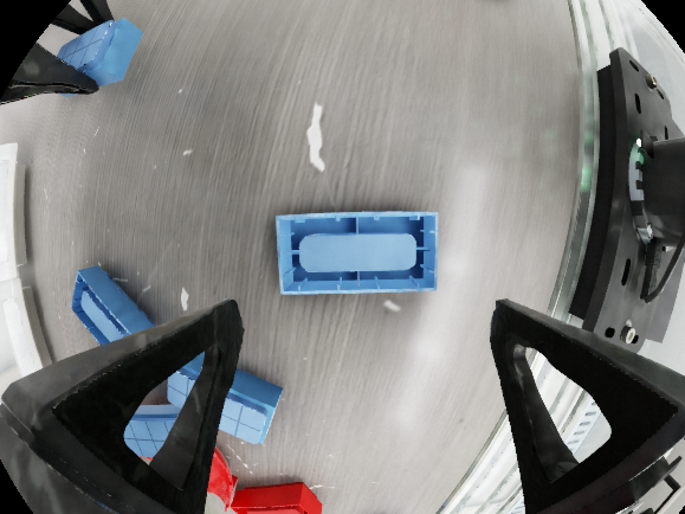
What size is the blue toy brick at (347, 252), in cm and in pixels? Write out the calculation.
True size ~ 6.5 cm
Edge pixels: (278, 254), (437, 251)
Apparent size = sqrt((437 - 278)**2 + (254 - 251)**2) = 159 px
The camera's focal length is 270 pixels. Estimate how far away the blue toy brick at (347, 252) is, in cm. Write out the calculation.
Depth = focal length * true size / apparent size = 270 * 6.5 / 159 = 11.0 cm
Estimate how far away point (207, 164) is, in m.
0.120
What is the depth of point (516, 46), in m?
0.104
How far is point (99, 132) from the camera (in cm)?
11.1
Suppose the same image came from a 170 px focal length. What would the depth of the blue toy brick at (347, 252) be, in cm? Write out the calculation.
Depth = focal length * true size / apparent size = 170 * 6.5 / 159 = 6.9 cm
